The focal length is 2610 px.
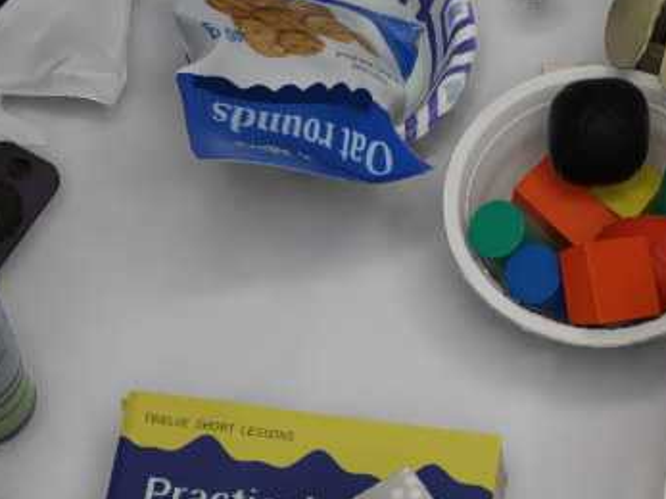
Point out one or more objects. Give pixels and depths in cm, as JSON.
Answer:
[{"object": "red block", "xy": [622, 265], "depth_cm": 125.0}, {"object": "black ball", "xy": [595, 148], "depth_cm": 127.6}]

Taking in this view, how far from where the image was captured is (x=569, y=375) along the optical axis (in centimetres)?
131.1

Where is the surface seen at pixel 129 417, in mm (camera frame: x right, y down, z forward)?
(-98, 81, 1270)

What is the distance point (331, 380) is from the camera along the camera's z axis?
4.326ft

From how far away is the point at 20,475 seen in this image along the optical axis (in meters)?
1.307

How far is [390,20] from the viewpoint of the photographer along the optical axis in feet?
4.580

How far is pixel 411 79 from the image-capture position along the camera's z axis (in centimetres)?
139.2

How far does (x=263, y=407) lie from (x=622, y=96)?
23.3 cm

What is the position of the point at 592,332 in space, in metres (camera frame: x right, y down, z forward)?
(0.125, 0.040, 1.254)

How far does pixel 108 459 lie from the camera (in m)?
1.308

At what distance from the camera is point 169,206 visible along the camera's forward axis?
136.9 centimetres

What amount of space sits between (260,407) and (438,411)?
0.319 feet

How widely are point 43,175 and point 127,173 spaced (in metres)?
0.044

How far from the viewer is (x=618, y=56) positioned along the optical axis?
4.288ft

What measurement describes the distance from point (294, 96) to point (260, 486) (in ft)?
0.647
